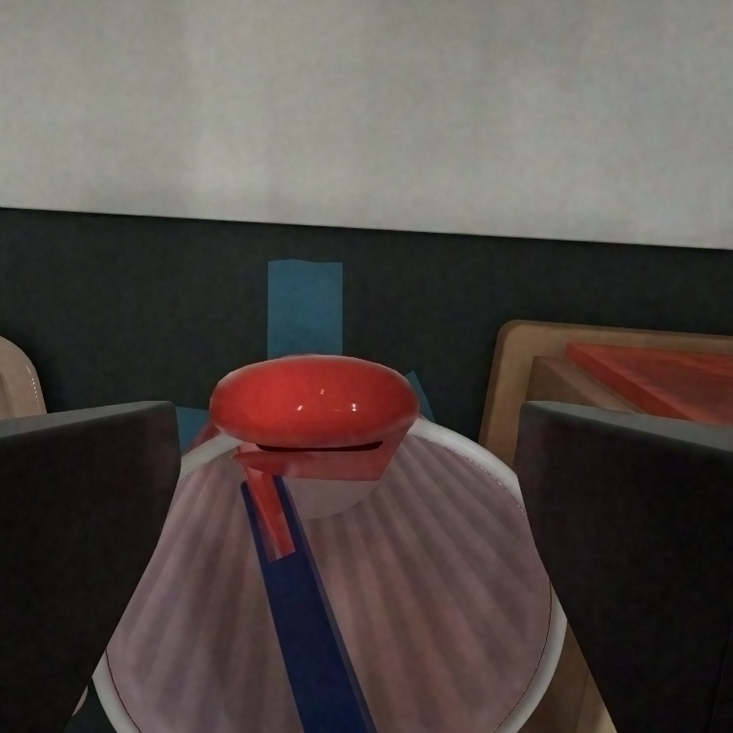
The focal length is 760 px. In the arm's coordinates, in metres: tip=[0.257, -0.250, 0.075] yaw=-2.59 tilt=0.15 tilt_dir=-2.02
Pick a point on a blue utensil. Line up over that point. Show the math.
Blue utensil: at (319, 710)
Going straight down, the gripper lands at: (342, 409)
Gap right in the picture ≈ -0.003 m
Gap up in the picture ≈ -0.081 m
Picture right, in the arm's axes = (cos(yaw), sin(yaw)) = (cos(-2.59), sin(-2.59)) = (-0.852, -0.524)
Picture up, in the arm's axes = (-sin(yaw), cos(yaw)) = (0.524, -0.852)
Move = gap right × picture right + gap up × picture up = -0.003 × (-0.852, -0.524) + (-0.081) × (0.524, -0.852) = (-0.040, 0.071) m
Target = tip + move = (0.257, -0.250) + (-0.040, 0.071) = (0.217, -0.179) m
Length of the move = √((-0.040)² + 0.071²) = 0.081 m
Lined up to begin with (within 0.02 m)? 0.081 ≥ 0.02, so no
